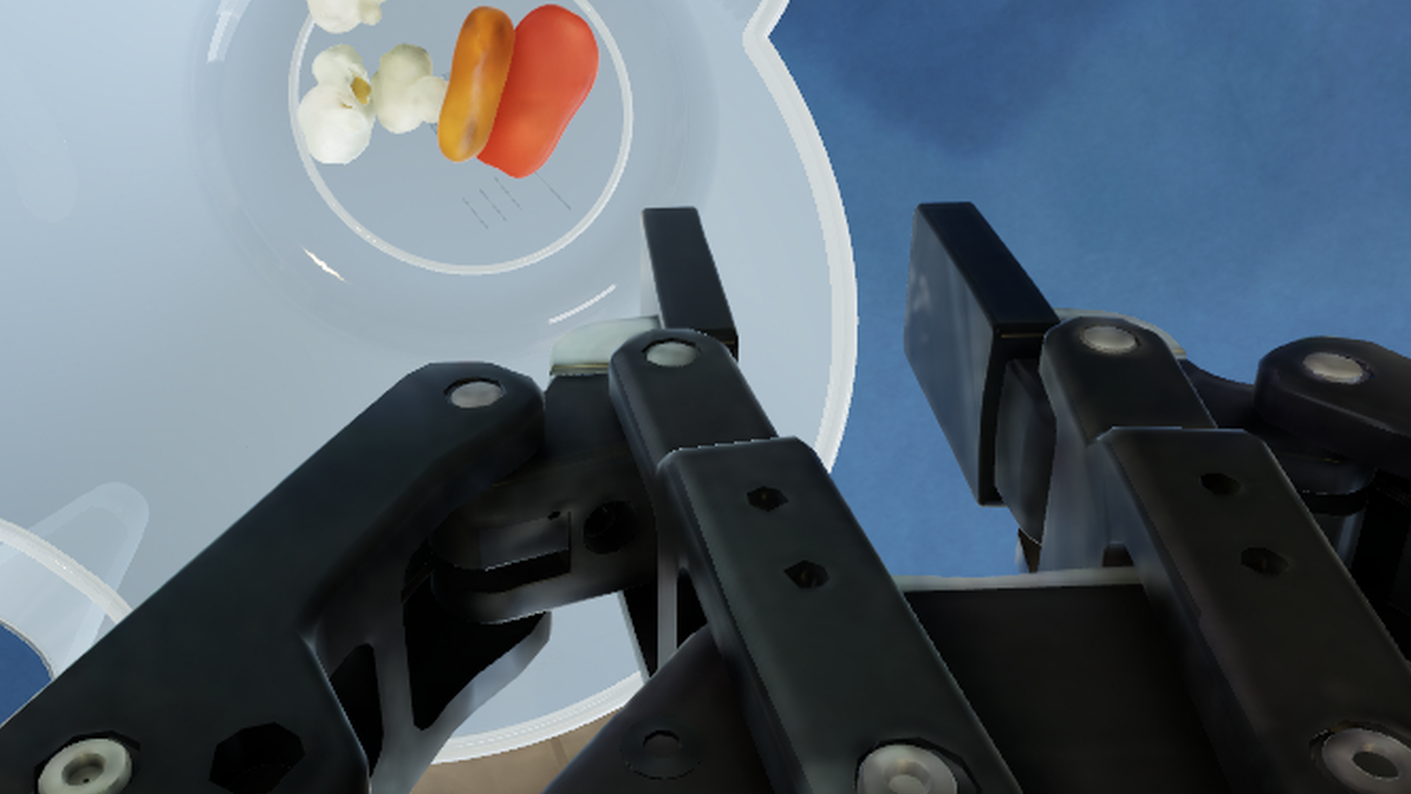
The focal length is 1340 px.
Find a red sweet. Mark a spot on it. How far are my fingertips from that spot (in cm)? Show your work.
Where the fingertips would meet: pixel (802, 275), depth ≈ 17.1 cm
Red sweet: pixel (533, 119), depth ≈ 26.6 cm
Forward = object depth − fingertip depth = 26.6 − 17.1 = 9.5 cm
Right of the fingertips ≈ -3.9 cm
Down from the fingertips ≈ -2.9 cm
Straight-line distance = √(forward² + right² + down²) = √(9.5² + (-3.9)² + (-2.9)²) = 10.7 cm
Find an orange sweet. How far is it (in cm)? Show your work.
Position in the image: (489, 35)
Edges: (455, 163), (494, 6)
Span in the image = √((494 − 455)² + (163 − 6)²) = 162 px
Real span ≈ 3.1 cm
Depth = focal length × real span / span in the image = 1340 × 3.1 / 162 = 25.6 cm
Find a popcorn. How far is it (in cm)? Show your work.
Position in the image: (342, 90)
Edges: (336, 45), (336, 163)
Span in the image = 163 − 45 = 118 px
Real span ≈ 2.3 cm
Depth = focal length × real span / span in the image = 1340 × 2.3 / 118 = 26.1 cm
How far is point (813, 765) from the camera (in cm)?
7.3
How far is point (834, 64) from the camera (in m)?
0.27
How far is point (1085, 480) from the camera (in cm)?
11.0
